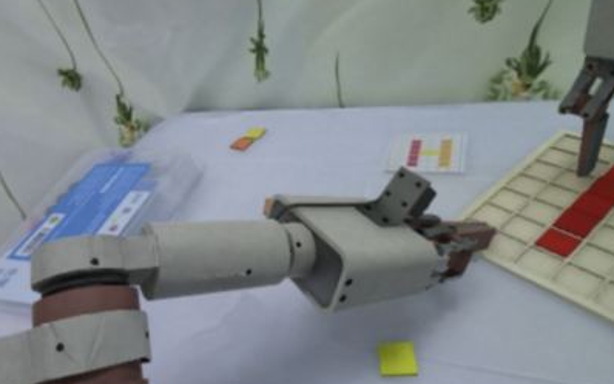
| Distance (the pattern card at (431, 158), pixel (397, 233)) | 25 centimetres |
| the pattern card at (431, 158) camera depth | 52 centimetres |
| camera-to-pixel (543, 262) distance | 38 centimetres |
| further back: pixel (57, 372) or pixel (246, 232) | Pixel (246, 232) |
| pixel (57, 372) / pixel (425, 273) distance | 22 centimetres |
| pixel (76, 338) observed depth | 17 centimetres |
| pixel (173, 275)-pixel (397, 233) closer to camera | Pixel (173, 275) |
